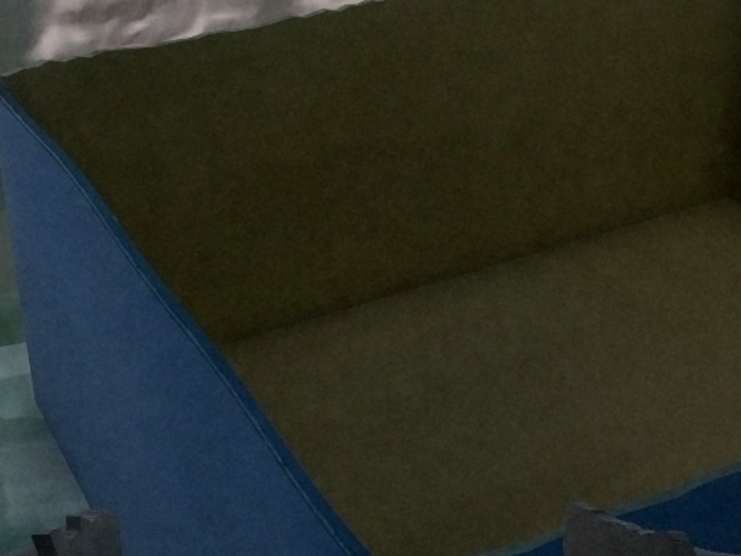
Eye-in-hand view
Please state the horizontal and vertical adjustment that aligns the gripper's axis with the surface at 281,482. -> left: 6 millimeters and down: 26 millimeters
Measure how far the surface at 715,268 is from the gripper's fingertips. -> 425 millimeters
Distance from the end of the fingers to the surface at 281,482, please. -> 124 millimeters
